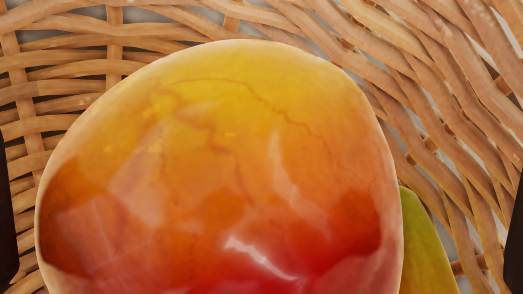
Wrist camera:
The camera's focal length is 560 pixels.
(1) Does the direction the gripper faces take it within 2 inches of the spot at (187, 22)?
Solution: yes
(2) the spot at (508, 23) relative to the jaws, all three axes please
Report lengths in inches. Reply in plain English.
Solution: Seen from the gripper's frame, the fingertips reach the spot at (508, 23) by moving 1.5 inches to the right, 0.9 inches up and 0.6 inches forward.
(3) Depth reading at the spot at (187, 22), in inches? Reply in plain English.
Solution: The estimated depth of the spot at (187, 22) from the camera is 5.2 inches.
